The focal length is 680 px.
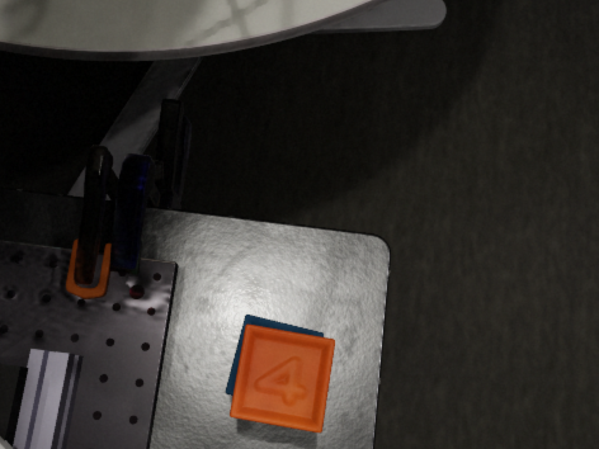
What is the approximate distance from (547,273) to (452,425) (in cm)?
34.2

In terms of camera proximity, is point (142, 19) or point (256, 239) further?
point (142, 19)

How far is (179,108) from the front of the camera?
0.565 meters

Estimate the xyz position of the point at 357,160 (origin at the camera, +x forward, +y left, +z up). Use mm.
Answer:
(1343, -113, 126)

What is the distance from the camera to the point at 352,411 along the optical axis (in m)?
0.493

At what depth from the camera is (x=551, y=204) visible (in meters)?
1.338

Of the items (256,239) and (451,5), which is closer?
(256,239)

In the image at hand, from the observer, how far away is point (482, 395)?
4.032 ft

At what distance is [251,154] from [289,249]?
0.837 meters

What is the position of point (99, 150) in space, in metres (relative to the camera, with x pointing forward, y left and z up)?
(0.474, 0.140, 0.052)

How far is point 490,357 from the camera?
1249 millimetres

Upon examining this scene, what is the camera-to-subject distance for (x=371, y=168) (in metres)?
1.340

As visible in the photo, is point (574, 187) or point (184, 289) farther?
point (574, 187)

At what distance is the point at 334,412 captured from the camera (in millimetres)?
492

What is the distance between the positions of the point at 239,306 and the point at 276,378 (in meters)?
0.122

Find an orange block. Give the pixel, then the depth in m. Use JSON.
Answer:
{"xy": [287, 390], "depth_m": 0.390}

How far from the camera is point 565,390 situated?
1239 mm

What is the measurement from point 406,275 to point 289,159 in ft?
1.049
